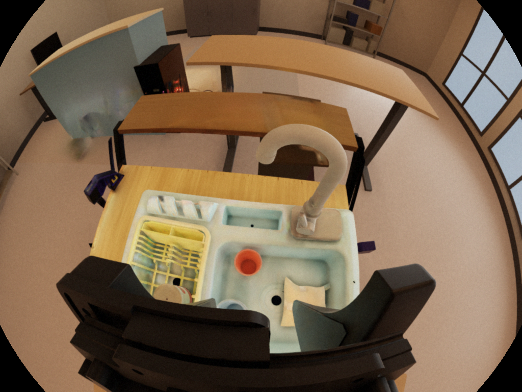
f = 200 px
Question: Need the left-right offset of the yellow dish rack at (157, 233) wrt the fingertips.
(A) left: 0.160 meters
(B) right: 0.160 meters
Answer: A

Question: Do you need to move left to be aligned with the red cup at (248, 261)?
(A) Yes
(B) No
Answer: A

Question: Is the surface at (286, 322) positioned to the left or right of the gripper in this frame?
(A) left
(B) right
Answer: B

Question: how far is the surface at (354, 149) off the gripper line vertically in the hand cam
(A) up: 0.088 meters
(B) down: 0.088 meters
Answer: A

Question: What's the offset between my fingertips and the surface at (352, 146), per axis of my own frame?
(A) left: 0.214 meters, up: 0.095 meters, forward: 0.320 meters
(B) right: 0.214 meters, up: 0.095 meters, forward: 0.320 meters
(C) left: 0.214 meters, down: 0.095 meters, forward: 0.320 meters
(D) right: 0.214 meters, down: 0.095 meters, forward: 0.320 meters
Answer: B

Question: Which way to the surface at (354, 149) from the tool tip, left or right?
(A) right
(B) left
Answer: A

Question: Determine the vertical component, in the gripper camera image, of the surface at (286, 322)'s offset from the gripper's pointing line.
(A) down: 0.158 meters
(B) up: 0.158 meters
Answer: A

